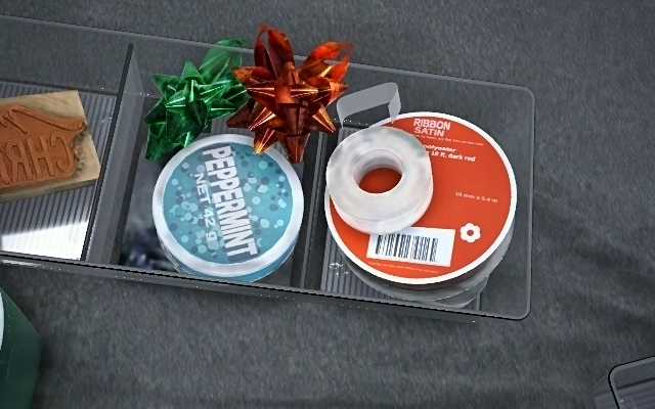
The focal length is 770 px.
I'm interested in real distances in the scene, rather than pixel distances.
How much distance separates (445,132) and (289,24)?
0.445ft

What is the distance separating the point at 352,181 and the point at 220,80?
9.9 cm

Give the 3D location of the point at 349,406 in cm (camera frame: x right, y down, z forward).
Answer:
(1.2, 10.8, 40.9)

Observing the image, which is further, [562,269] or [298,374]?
[562,269]

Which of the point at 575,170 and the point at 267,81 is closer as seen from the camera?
the point at 267,81

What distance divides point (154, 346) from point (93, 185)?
0.097 metres

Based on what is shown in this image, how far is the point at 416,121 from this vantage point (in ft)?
1.373

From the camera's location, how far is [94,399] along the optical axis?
0.401 meters

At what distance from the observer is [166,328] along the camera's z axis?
1.364 ft

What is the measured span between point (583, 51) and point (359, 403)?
0.871 ft

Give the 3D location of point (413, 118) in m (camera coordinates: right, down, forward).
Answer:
(0.047, -0.047, 0.420)

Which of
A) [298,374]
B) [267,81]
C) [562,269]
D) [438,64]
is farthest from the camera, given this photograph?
[438,64]

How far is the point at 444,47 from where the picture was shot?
0.486m

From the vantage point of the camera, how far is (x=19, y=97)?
40.4 centimetres

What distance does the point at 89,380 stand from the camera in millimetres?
404

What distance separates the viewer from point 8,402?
1.124 ft

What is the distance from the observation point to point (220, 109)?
409mm
